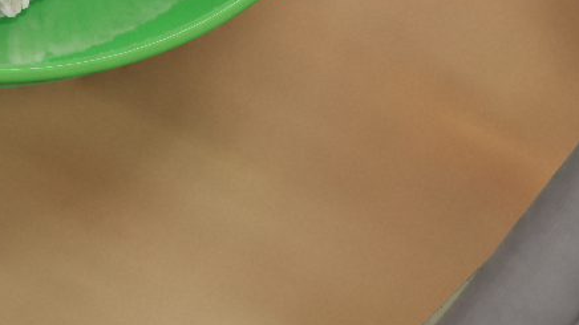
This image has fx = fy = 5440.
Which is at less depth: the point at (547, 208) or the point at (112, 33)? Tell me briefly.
The closer one is the point at (547, 208).
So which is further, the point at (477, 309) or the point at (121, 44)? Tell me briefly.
The point at (121, 44) is more distant.
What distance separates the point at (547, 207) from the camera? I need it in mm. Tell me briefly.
662 mm or so.
